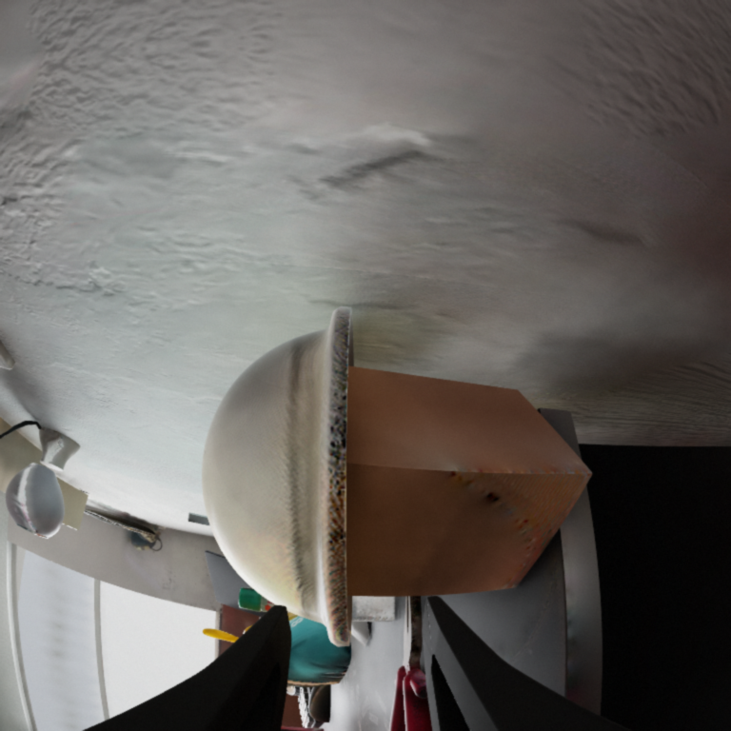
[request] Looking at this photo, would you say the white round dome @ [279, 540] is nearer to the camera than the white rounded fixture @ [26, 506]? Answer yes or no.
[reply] Yes.
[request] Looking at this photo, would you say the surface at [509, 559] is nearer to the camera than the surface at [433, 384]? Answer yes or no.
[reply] Yes.
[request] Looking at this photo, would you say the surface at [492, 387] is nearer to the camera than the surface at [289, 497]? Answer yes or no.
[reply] No.
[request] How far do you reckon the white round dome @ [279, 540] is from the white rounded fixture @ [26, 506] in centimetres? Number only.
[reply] 45.5
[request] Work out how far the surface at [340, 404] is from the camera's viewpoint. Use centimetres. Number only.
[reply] 9.1
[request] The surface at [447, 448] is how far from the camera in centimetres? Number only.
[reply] 10.7
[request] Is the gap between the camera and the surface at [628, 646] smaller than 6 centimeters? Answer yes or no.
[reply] No.
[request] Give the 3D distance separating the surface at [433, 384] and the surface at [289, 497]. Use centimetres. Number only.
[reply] 8.2
